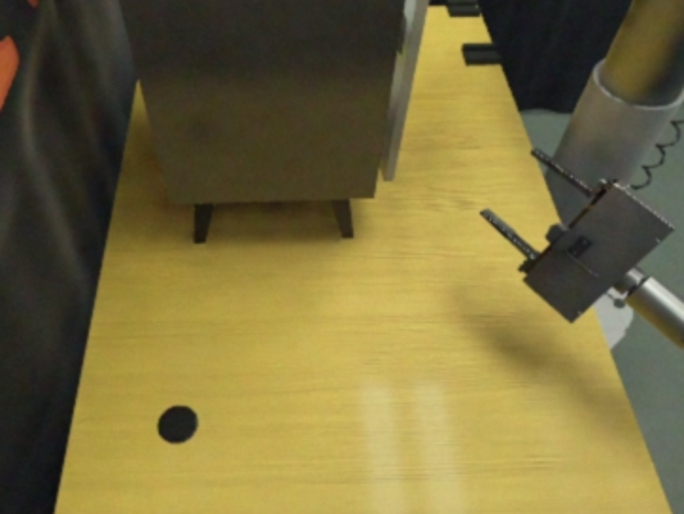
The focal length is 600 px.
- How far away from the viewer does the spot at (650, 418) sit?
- around 66.6 inches
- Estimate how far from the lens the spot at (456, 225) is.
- around 42.1 inches
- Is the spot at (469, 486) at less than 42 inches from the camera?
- yes
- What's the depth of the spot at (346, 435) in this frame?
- around 32.3 inches
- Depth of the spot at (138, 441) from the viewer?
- around 31.2 inches
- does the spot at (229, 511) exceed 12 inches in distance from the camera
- yes
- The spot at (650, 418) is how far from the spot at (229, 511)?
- around 53.9 inches
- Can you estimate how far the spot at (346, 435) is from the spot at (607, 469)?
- around 13.7 inches
